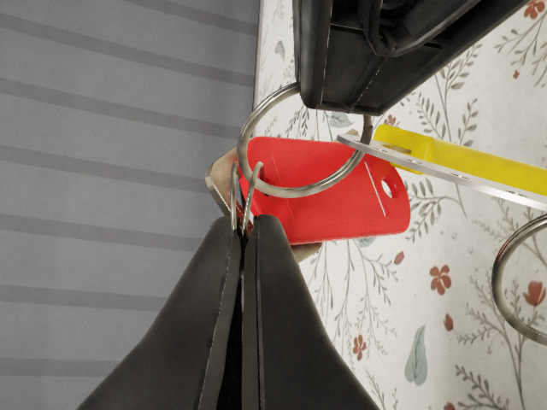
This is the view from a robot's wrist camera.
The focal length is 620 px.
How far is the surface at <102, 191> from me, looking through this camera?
54.3 centimeters
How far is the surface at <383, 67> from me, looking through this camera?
9.0 centimeters
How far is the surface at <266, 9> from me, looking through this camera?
58.8 centimeters
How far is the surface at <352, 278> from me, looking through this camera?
40.0 centimeters
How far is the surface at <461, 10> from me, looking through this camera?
8.1 centimeters
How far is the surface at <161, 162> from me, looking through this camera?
57.1 centimeters
